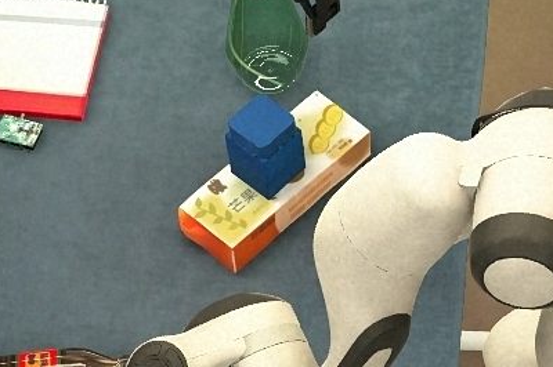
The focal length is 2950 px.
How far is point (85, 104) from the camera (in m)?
3.590
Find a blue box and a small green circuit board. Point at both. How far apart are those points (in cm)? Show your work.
Blue box: pixel (249, 141), depth ≈ 336.8 cm
Small green circuit board: pixel (31, 134), depth ≈ 356.2 cm
Offset in the image plane ≈ 26.6 cm
Depth offset = 356.2 - 336.8 = 19.4 cm
Straight-line distance = √(offset in the image plane² + depth offset²) = √(26.6² + 19.4²) = 32.9 cm
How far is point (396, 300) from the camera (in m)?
2.712
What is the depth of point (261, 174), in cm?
339.7
